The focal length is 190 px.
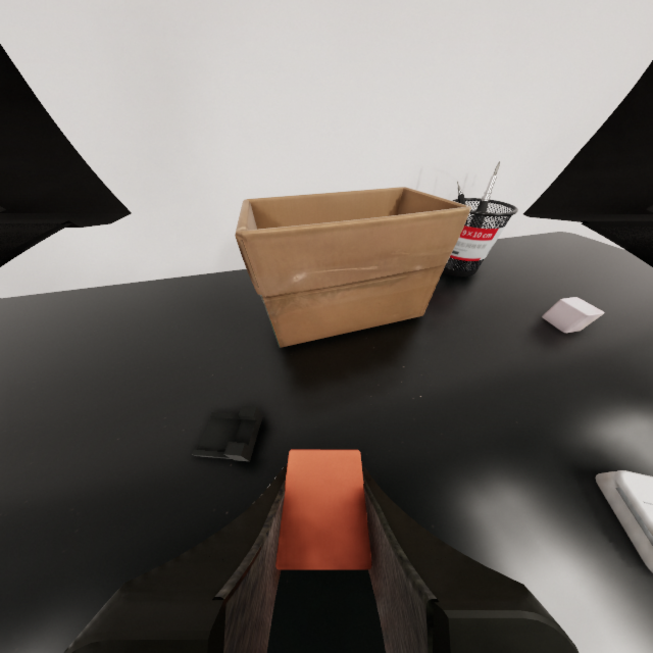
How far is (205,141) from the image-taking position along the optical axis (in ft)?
0.847

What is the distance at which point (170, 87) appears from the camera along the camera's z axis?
223 mm

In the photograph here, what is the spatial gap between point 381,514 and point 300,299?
152 millimetres

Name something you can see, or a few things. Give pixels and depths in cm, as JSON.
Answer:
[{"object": "brown box", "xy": [302, 241], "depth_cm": 13.7}, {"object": "white block", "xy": [565, 319], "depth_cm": 23.7}, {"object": "black mesh pen holder", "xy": [471, 238], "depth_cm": 29.1}, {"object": "orange block", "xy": [320, 520], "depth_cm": 7.2}]

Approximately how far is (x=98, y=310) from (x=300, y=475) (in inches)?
15.38

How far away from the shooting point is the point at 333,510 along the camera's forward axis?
0.074 metres

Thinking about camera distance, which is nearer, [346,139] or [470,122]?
[346,139]

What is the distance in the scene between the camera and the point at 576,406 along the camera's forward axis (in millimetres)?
178

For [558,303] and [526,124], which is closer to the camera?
[558,303]

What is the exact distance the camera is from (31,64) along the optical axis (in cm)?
19.5

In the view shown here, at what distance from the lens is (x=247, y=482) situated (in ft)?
0.464

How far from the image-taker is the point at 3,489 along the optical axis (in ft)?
0.458

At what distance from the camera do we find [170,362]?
21.6cm

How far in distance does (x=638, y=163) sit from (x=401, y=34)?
0.424 meters

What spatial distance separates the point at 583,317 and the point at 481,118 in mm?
343

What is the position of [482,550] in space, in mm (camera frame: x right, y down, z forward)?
(96, 138, 117)

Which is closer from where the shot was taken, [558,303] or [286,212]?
[286,212]

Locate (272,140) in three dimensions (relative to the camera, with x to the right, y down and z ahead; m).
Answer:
(-0.077, -0.267, 0.272)
